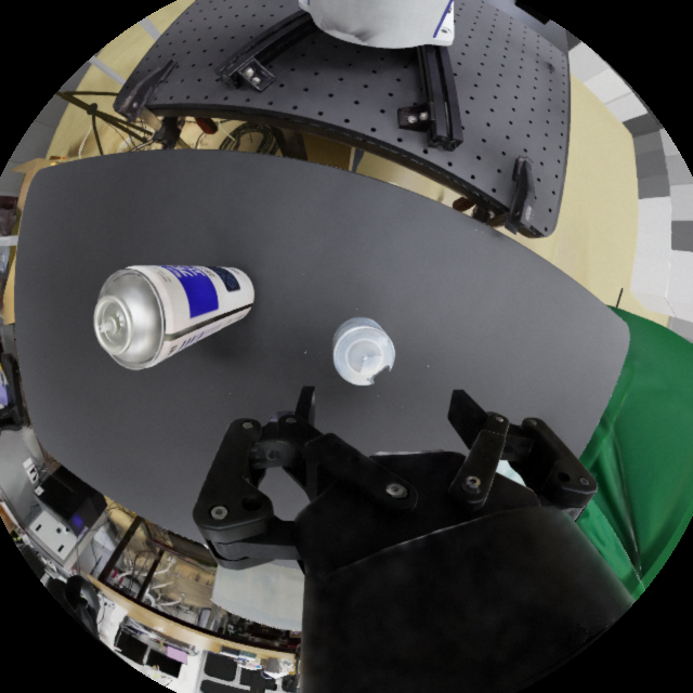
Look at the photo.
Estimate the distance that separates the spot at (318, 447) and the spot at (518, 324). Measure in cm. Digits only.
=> 31.9
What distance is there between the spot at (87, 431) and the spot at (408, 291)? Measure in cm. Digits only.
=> 60.8
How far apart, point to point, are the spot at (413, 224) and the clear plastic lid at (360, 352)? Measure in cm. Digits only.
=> 15.1
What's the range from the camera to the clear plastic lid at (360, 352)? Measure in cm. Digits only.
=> 24.4
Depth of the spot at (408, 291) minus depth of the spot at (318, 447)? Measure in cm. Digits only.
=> 19.4
